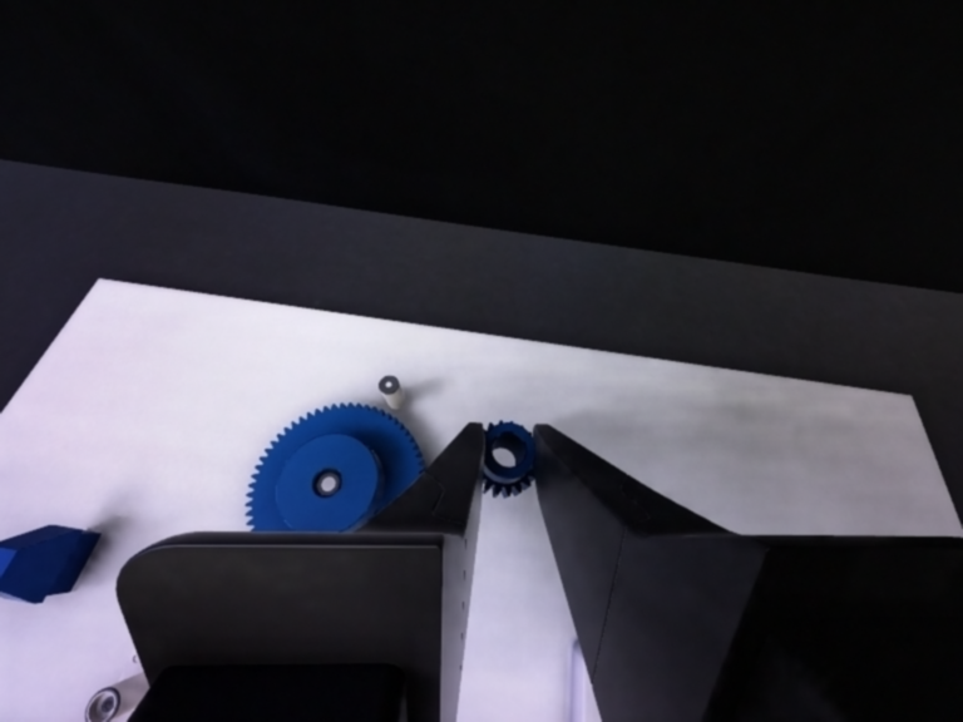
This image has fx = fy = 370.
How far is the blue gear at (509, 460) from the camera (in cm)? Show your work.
Real size: about 2.2 cm
Endpoints: (509, 422), (509, 496)
Apparent size = 496 - 422 = 74 px
Depth = focal length * real size / apparent size = 370 * 2.2 / 74 = 11.0 cm
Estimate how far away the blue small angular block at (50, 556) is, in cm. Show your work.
Real size: about 2.2 cm
Endpoints: (50, 525), (50, 595)
Apparent size = 595 - 525 = 70 px
Depth = focal length * real size / apparent size = 370 * 2.2 / 70 = 11.6 cm
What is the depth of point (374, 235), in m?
0.203
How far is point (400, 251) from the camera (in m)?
0.199
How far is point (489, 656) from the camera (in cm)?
12.1
